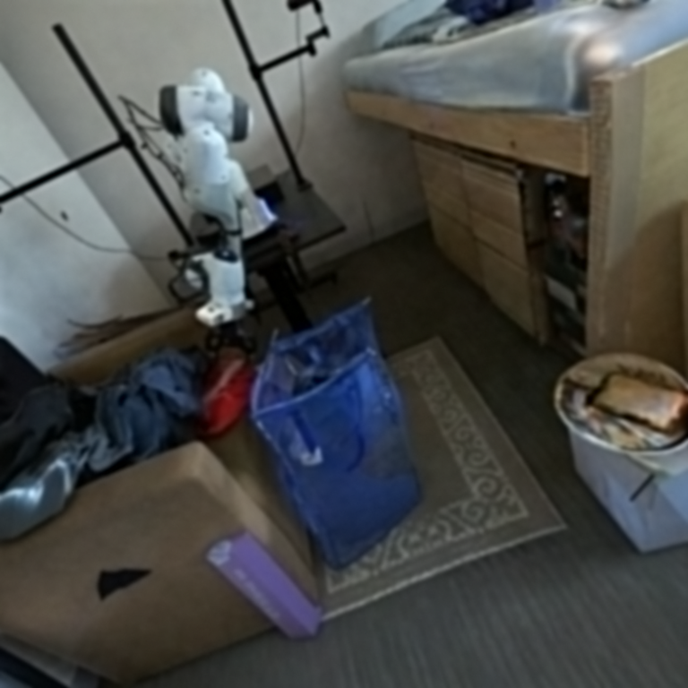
Input: Give me the range from the camera to the red bag seen at [226, 390].
Output: 1280 mm.
Input: How far back from the lens is point [479, 637]?
Output: 1013 mm.
Input: what is distance of point [245, 64] to the camera
Output: 2302 mm.
Input: Which one's further back, the grey-blue clothing seen at [57, 460] or the blue garment seen at [166, 372]?
Output: The blue garment.
Input: From where this photo was taken, how far away is point [481, 108]?
Output: 1104 mm.
Input: depth of point [107, 113]
Output: 1445 mm.
Input: I want to know how far the blue garment seen at [166, 372] is from the blue open-top container seen at [326, 496].
Output: 542 mm.
Input: what depth is the blue open-top container seen at [326, 496] at
Output: 1082 mm.
